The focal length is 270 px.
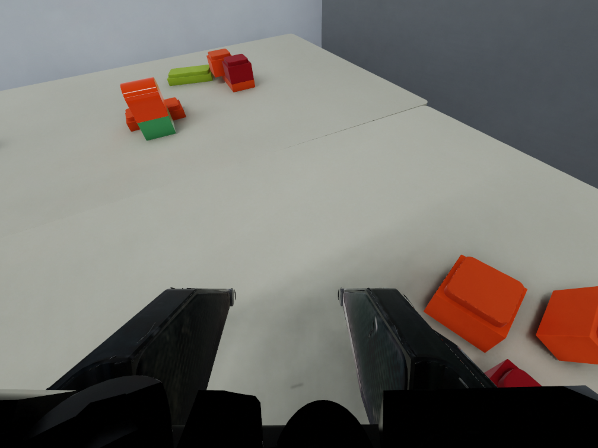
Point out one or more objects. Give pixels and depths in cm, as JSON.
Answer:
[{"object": "orange square block", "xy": [460, 299], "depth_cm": 12.4}, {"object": "long lime green block", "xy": [204, 72], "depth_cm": 38.8}, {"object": "orange-green block", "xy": [157, 124], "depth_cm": 28.2}]

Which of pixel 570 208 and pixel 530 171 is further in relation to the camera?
pixel 530 171

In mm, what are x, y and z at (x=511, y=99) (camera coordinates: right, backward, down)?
(315, -402, -185)

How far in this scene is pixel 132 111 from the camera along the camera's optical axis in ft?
0.870

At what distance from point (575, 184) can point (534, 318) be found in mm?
133

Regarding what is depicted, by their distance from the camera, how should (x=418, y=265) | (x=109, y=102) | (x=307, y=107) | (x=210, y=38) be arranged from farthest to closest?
(x=210, y=38), (x=109, y=102), (x=307, y=107), (x=418, y=265)

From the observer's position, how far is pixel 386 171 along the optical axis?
22.9 centimetres

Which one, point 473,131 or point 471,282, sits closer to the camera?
point 471,282

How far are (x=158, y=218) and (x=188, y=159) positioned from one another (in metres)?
0.079

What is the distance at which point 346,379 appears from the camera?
12.7cm

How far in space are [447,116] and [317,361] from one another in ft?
0.913

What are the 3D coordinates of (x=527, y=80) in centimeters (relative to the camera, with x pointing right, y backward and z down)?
(31.9, -37.8, -20.1)

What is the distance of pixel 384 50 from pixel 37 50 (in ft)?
1.884

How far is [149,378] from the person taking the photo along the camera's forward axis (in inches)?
0.57

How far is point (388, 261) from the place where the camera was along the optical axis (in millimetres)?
169

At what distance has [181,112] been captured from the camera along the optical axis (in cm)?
31.5

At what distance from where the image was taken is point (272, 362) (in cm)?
13.4

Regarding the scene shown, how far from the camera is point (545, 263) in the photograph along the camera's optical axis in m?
0.162
